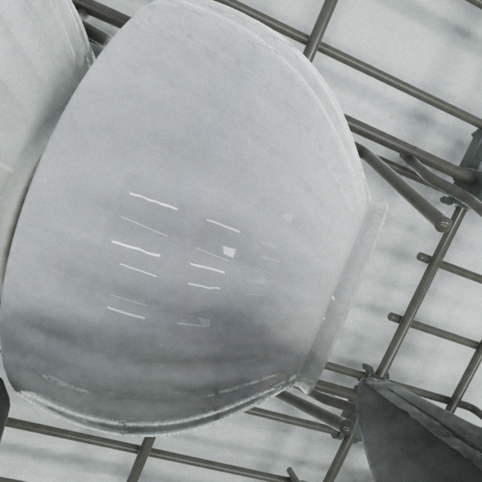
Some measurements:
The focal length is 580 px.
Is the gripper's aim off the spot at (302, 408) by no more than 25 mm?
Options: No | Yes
No
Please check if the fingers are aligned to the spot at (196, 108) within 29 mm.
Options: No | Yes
No
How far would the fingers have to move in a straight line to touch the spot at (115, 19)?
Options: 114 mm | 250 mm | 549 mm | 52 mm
114 mm
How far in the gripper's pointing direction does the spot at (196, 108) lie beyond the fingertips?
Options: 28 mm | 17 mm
17 mm
